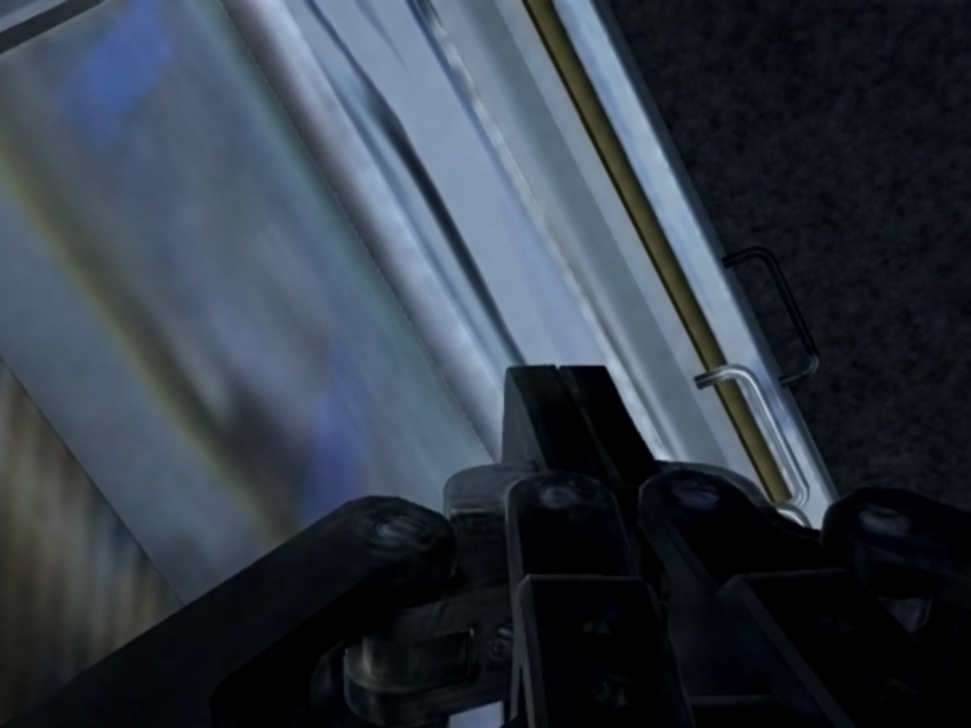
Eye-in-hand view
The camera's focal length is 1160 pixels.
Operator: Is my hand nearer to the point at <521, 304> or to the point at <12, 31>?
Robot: The point at <12, 31> is nearer.
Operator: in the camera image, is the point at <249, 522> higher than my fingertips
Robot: No.
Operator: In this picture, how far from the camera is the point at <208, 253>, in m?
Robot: Looks like 0.201 m.
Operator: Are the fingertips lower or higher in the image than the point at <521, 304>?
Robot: The fingertips are lower in the image.
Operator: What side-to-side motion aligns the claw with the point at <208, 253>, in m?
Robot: For the point at <208, 253>: 0.053 m to the left.
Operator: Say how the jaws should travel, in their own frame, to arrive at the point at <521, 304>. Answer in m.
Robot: In the end effector's own frame, reaching the point at <521, 304> takes a move of 0.025 m to the right, 0.044 m down and 0.173 m forward.
